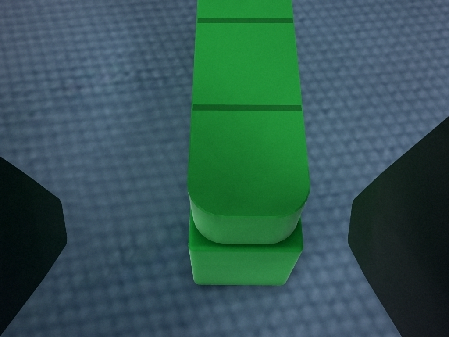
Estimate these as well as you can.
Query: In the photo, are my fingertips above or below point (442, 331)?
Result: above
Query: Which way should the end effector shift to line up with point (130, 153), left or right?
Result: left
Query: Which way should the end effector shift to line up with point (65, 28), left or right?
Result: left
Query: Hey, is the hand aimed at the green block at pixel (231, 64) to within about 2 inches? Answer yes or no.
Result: yes
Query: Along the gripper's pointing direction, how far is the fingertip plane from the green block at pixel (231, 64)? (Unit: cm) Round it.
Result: ~3 centimetres
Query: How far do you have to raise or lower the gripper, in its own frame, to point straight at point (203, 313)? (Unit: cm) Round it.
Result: down: 5 centimetres
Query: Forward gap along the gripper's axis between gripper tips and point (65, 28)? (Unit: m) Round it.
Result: ~0.13 metres
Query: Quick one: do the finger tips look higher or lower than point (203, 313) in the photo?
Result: higher
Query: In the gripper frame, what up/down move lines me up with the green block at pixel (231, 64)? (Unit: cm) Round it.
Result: up: 3 centimetres
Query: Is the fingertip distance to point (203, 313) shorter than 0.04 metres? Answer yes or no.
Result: no
